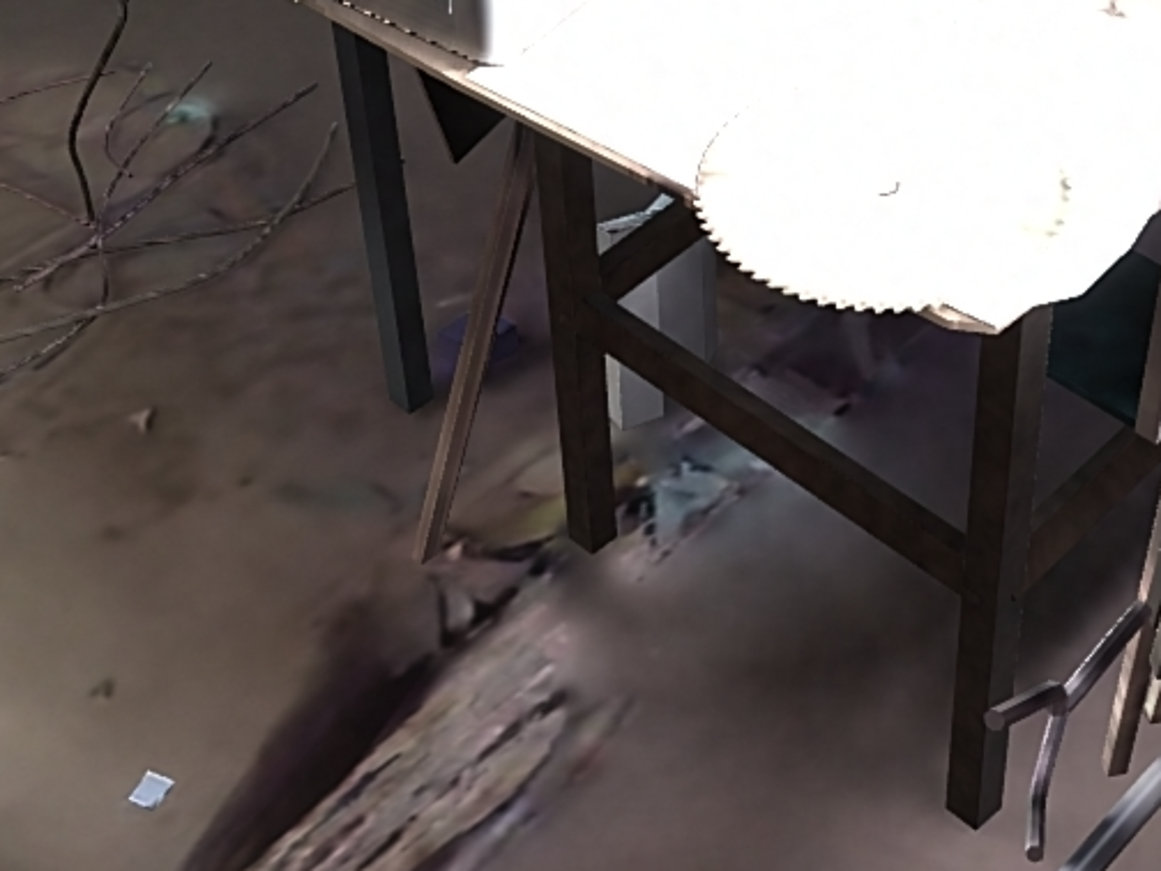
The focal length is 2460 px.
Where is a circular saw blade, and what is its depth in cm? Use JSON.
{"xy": [950, 220], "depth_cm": 193.7}
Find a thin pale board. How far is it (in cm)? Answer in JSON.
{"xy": [683, 5], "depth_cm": 217.8}
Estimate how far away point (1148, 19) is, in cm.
212.3
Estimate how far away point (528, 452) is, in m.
3.140
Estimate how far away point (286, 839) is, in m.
2.733
